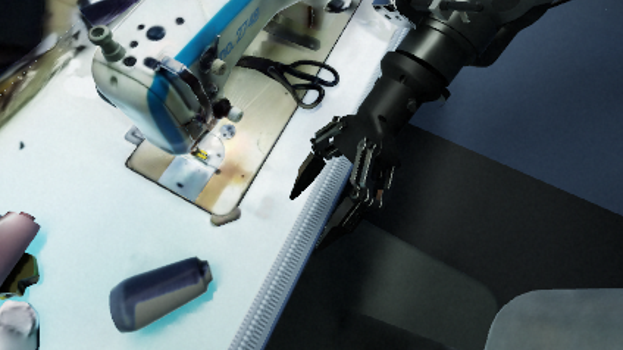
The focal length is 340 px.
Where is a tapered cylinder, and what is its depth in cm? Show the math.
Pixel: (169, 294)
Endpoints: (150, 270), (171, 312)
Size in pixels = sqrt((171 - 150)**2 + (312 - 270)**2) = 47 px
Real size ~ 5.5 cm
Depth = focal length * real size / size in pixels = 340 * 5.5 / 47 = 39.8 cm
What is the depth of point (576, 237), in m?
1.174
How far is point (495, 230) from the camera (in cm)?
118.9
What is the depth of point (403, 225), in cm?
120.0
